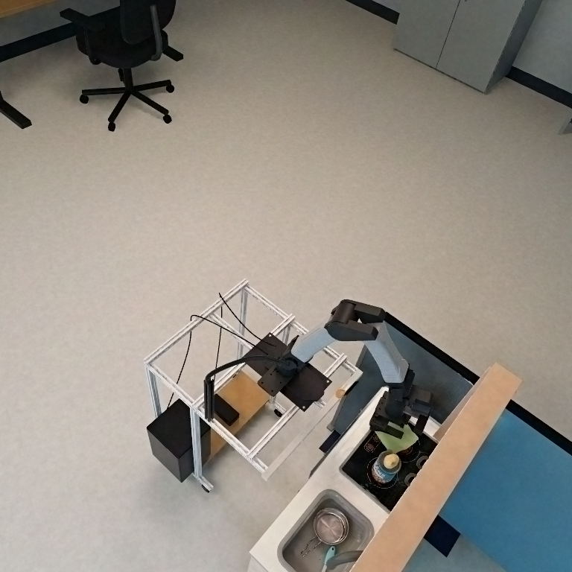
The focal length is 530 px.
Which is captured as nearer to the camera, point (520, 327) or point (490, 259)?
point (520, 327)

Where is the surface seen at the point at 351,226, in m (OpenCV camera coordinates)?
(0.391, -0.351, 3.141)

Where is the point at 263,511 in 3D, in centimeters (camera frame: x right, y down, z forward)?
(-9.0, 89.1, 209.4)

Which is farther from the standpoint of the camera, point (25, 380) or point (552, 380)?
point (552, 380)

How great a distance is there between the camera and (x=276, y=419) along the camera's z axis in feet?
7.670

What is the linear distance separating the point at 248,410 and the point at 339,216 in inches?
55.61

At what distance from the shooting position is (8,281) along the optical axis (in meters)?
2.636

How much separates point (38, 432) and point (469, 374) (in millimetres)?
1721

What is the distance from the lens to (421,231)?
318.3 centimetres

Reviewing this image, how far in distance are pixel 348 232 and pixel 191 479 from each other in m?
1.642

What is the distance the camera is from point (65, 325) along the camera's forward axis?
2.514 m

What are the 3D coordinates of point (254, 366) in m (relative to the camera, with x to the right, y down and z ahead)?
(-0.099, 0.251, 1.661)

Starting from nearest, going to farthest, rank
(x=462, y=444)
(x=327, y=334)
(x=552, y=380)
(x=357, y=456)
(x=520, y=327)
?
(x=462, y=444) < (x=327, y=334) < (x=357, y=456) < (x=552, y=380) < (x=520, y=327)

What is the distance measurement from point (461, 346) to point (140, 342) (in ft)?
5.221

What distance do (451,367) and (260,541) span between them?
2.405 feet

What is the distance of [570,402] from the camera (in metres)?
2.557

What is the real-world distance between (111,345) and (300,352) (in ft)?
4.287

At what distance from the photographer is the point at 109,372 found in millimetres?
2389

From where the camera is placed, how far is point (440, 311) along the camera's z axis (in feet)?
9.240

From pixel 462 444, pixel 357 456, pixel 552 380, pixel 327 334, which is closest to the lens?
pixel 462 444

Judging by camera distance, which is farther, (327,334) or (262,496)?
(262,496)

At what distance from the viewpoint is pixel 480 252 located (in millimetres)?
3124

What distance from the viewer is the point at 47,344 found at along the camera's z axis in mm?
2443
